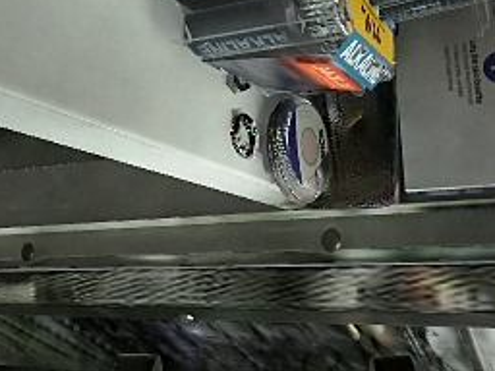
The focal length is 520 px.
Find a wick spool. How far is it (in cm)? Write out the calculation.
Position in the image: (300, 126)
Edges: (298, 97), (298, 202)
Size in pixels = 202 - 97 = 105 px
Real size ≈ 4.2 cm
Distance = focal length · real size / size in pixels = 520 · 4.2 / 105 = 20.8 cm
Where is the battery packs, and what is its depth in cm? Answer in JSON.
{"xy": [252, 12], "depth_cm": 13.2}
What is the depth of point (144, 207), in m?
0.289
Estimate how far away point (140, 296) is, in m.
0.243
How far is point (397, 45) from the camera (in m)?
0.204
